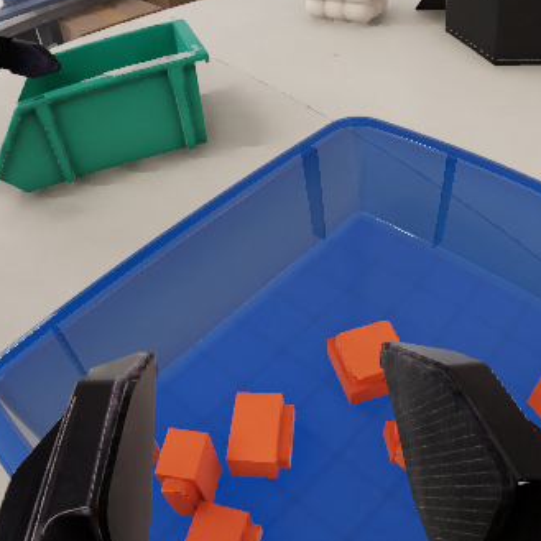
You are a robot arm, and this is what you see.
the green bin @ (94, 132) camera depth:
363 mm
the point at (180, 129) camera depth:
384 mm
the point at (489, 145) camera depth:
368 mm
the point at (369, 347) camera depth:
220 mm
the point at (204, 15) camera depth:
702 mm
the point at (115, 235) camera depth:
325 mm
